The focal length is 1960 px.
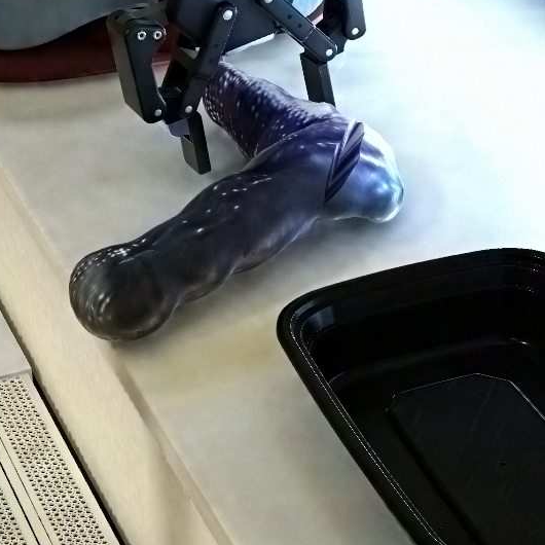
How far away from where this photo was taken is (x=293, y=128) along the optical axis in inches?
42.20

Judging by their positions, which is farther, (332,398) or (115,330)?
(115,330)

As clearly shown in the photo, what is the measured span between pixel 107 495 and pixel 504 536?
1.244 feet

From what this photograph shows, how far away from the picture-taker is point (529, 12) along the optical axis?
1281 millimetres

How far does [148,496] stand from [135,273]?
5.95 inches

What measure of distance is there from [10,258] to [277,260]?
0.965ft

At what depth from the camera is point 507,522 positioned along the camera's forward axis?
2.726 feet

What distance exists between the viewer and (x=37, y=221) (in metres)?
1.077

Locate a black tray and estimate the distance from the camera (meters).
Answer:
(517, 436), 0.882 meters

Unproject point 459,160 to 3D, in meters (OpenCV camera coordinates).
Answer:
(0.106, -0.063, 1.113)

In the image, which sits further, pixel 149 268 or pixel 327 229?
pixel 327 229

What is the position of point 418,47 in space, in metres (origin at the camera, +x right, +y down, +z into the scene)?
(0.092, -0.143, 1.244)

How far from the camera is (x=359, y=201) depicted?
101.5 cm

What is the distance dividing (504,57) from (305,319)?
14.88 inches

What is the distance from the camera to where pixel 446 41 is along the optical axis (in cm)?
125.0

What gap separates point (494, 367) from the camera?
933 millimetres

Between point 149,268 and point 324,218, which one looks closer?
point 149,268

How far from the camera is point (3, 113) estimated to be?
119.2cm
